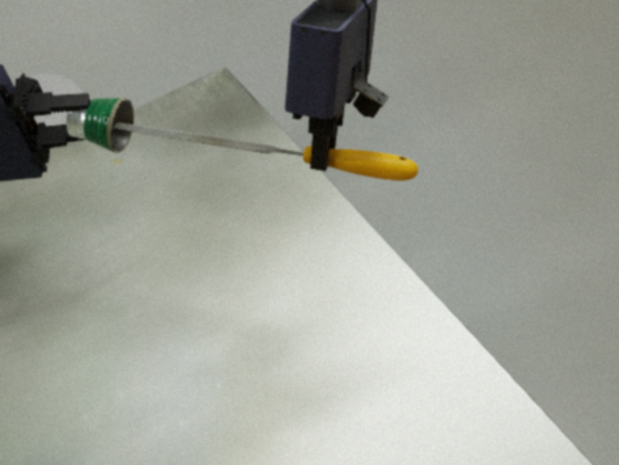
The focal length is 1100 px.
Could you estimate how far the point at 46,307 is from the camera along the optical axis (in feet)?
3.997

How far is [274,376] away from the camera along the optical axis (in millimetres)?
1148

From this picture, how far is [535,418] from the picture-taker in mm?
1104

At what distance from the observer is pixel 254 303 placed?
3.971 ft

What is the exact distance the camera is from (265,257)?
1.252 metres

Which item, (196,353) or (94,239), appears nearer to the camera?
(196,353)

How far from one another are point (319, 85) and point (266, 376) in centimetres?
33.3

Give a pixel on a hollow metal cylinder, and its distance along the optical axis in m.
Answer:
(105,134), 1.124 m

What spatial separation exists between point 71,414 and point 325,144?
380mm

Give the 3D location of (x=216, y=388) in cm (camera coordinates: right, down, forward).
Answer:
(-9.6, 16.2, 114.2)

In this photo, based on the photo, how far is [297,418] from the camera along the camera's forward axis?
3.657 feet

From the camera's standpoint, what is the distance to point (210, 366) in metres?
1.160

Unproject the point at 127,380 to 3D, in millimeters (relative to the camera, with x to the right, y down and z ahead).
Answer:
(-190, 155, 1152)

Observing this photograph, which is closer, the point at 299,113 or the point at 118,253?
the point at 299,113

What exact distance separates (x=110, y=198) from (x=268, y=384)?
1.085ft

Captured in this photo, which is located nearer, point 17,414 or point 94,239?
point 17,414

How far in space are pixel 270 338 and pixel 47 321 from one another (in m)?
0.246

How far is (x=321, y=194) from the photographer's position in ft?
4.299
